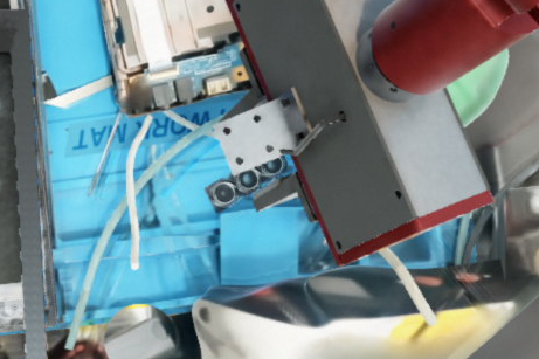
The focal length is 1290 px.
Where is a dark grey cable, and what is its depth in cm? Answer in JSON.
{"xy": [477, 230], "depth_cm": 77.0}
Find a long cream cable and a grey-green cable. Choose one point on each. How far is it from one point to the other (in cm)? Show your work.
Long cream cable: at (432, 318), depth ≈ 68.5 cm
Grey-green cable: at (84, 292), depth ≈ 75.3 cm
Offset in the image plane ≈ 19.0 cm
Depth offset = 75.3 − 68.5 = 6.8 cm
Total distance = √(offset in the image plane² + depth offset²) = √(19.0² + 6.8²) = 20.2 cm
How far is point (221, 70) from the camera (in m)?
0.760
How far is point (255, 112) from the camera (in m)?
0.637
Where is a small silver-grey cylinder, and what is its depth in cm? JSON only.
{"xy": [147, 351], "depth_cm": 74.7}
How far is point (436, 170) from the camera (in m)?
0.577
